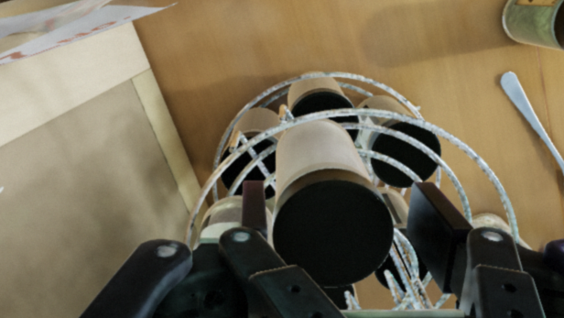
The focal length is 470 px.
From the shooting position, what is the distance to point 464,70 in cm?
38.8

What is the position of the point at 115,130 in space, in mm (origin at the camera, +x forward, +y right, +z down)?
(302, -106, -18)

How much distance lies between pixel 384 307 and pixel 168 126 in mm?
269

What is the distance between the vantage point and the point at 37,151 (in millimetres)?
223

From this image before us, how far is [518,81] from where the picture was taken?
389mm

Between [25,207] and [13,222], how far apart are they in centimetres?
1.0

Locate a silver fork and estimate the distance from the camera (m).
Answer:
(513, 88), 0.391 m

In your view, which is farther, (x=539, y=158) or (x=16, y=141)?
(x=539, y=158)

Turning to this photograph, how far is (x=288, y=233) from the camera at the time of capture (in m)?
0.174

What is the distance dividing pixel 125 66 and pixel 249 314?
27.5 cm

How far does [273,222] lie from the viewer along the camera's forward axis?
176 millimetres

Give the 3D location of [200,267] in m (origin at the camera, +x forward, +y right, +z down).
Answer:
(0.118, -0.020, 0.027)

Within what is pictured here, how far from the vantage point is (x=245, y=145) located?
226mm

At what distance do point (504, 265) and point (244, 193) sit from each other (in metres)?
0.077

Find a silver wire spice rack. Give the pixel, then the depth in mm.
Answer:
[272, 177], 264 mm

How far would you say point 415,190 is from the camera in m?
0.166

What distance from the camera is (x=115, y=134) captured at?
0.986 feet

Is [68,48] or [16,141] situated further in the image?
[68,48]

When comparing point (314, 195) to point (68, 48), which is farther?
point (68, 48)
